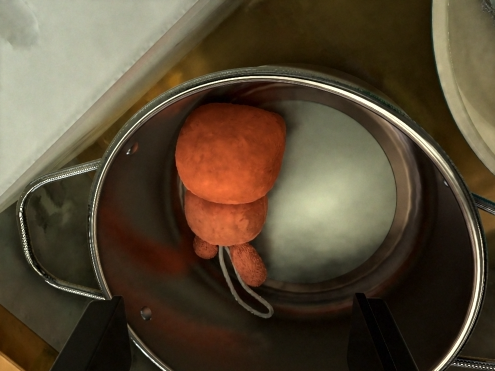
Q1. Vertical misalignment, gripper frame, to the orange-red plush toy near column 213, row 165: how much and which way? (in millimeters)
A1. Up by 25 mm.

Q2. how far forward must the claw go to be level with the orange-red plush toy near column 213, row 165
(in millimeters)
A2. 48 mm.

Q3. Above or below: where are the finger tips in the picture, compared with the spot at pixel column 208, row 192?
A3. Below.

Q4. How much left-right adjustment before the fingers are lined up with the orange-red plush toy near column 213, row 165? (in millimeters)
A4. Left by 9 mm.

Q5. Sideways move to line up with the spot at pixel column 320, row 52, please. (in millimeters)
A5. Right by 31 mm.

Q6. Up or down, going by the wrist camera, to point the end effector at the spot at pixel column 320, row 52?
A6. Up.

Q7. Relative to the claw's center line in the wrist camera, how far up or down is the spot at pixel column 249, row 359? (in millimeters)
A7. Down by 59 mm.

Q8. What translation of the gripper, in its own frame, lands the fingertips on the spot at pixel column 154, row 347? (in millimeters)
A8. Left by 32 mm, down by 42 mm, forward by 35 mm.

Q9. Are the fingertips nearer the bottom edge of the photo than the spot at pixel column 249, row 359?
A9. No.

